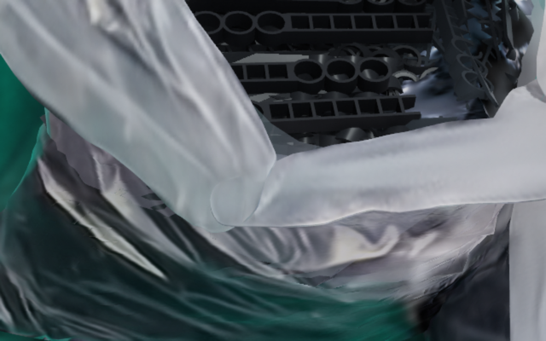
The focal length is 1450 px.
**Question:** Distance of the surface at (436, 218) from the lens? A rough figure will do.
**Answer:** about 15 inches

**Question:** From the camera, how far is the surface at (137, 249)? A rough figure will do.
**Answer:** about 16 inches

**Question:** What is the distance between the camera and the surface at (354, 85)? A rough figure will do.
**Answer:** about 16 inches

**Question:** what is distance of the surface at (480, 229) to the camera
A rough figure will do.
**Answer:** about 15 inches

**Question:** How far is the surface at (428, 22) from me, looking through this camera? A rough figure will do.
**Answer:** about 16 inches

